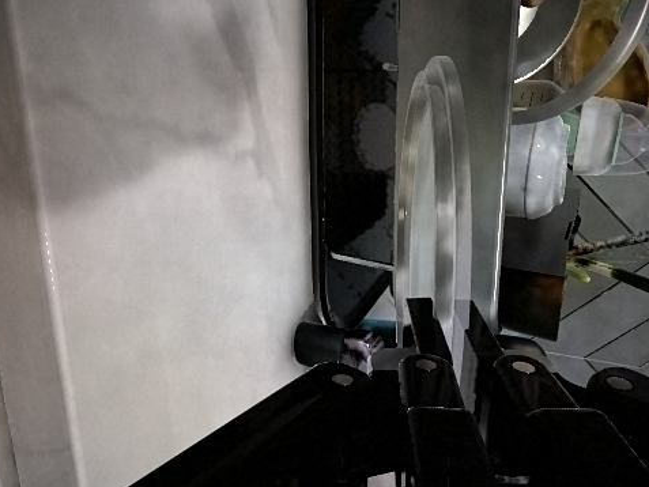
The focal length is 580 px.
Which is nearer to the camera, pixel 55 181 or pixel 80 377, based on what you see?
pixel 55 181

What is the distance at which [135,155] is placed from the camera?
9.33 inches

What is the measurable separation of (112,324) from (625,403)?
190mm

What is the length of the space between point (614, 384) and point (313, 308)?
0.308 metres

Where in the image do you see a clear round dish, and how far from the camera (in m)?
(433, 102), 0.169 m

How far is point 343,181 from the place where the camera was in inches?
16.50

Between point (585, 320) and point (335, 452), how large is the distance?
0.726m

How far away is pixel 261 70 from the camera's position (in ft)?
1.043

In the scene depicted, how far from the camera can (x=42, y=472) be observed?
0.239 metres

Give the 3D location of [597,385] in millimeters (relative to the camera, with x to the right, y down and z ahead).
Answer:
(55, 29, 117)

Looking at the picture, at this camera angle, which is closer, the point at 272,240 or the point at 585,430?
the point at 585,430

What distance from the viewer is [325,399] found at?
11.0 cm

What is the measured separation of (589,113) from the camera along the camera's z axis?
1.434ft

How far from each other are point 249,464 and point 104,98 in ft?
0.558

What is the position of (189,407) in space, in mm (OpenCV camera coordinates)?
(-67, 82, 291)

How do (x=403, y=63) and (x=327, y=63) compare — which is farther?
(x=327, y=63)

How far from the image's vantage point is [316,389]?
0.373 ft

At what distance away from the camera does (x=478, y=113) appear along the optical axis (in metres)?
0.312
